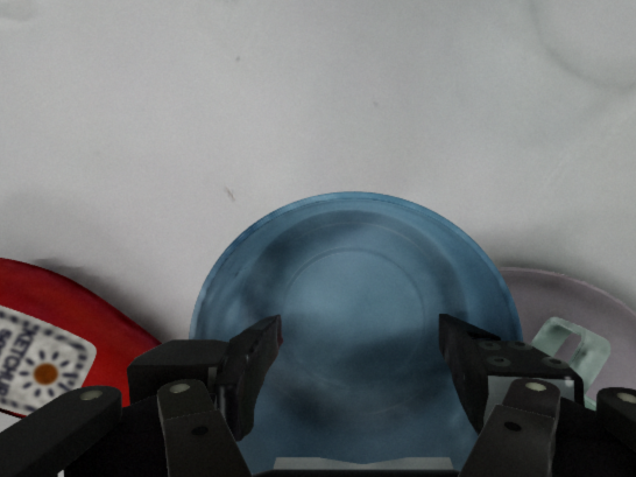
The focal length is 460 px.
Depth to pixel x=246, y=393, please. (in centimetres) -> 12.8
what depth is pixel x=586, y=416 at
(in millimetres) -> 99
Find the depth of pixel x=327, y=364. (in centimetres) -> 20.3
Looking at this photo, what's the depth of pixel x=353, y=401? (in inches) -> 8.1
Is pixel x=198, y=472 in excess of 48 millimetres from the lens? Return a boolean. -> True
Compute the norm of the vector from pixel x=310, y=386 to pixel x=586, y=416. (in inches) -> 5.0
